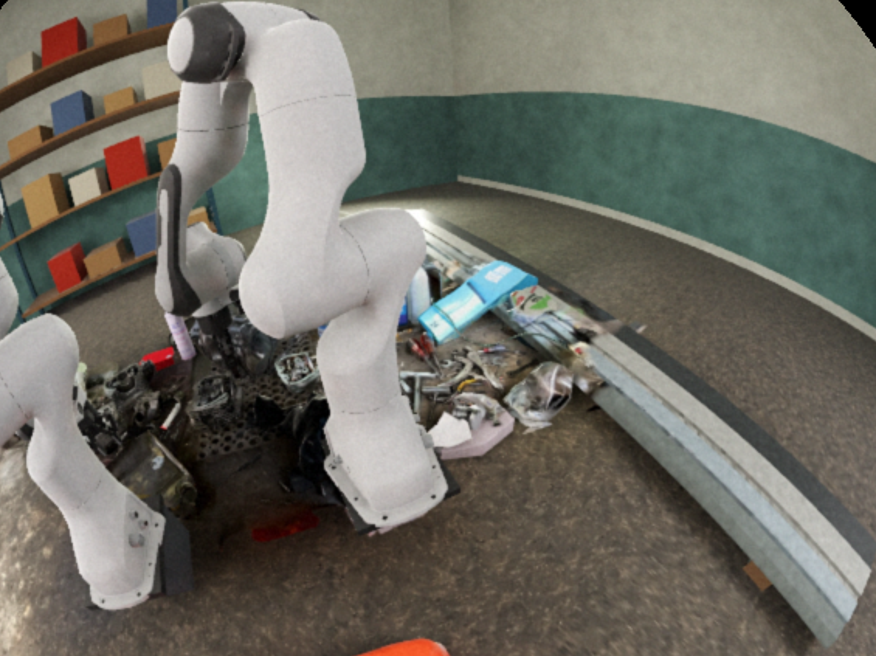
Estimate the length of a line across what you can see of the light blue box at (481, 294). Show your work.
Physical span ≈ 35.2 cm
Edges: (427, 331), (519, 269)
Span in the image = √((519 - 427)² + (331 - 269)²) = 111 px
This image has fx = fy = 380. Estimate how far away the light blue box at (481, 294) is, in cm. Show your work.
Depth = focal length · physical span / span in the image = 380 · 35.2 / 111 = 120.5 cm
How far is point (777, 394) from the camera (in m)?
0.816
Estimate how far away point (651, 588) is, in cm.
48.7
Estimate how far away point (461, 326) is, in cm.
114.5
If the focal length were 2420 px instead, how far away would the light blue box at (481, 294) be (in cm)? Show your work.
Depth = focal length · physical span / span in the image = 2420 · 35.2 / 111 = 767.4 cm
